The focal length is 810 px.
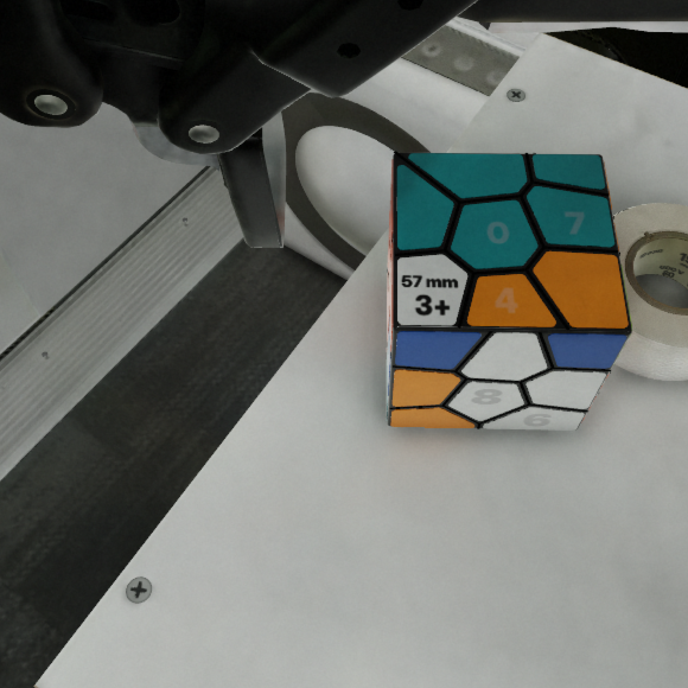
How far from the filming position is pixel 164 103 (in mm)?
105

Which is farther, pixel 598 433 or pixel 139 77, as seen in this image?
pixel 598 433

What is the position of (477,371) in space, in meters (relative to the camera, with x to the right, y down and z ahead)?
(0.035, 0.007, 0.211)

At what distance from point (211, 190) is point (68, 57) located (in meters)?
1.271

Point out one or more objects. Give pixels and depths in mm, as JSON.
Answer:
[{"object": "puzzle cube", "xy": [467, 348], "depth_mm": 201}]

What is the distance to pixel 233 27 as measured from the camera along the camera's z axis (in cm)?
9.4

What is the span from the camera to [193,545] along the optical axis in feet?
0.746

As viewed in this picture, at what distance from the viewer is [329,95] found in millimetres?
94

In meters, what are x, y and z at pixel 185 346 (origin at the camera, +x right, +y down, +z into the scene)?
(-0.233, 0.004, 1.196)

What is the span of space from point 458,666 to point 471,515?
0.041 meters

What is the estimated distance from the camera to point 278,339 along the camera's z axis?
3.936 ft

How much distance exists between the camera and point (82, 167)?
110.2cm

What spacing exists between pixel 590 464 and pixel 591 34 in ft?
2.990

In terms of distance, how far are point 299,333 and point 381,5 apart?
1128mm

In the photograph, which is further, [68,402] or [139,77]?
[68,402]

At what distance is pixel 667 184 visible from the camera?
290 mm

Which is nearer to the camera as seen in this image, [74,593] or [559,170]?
[559,170]

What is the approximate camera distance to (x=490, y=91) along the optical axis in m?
0.782
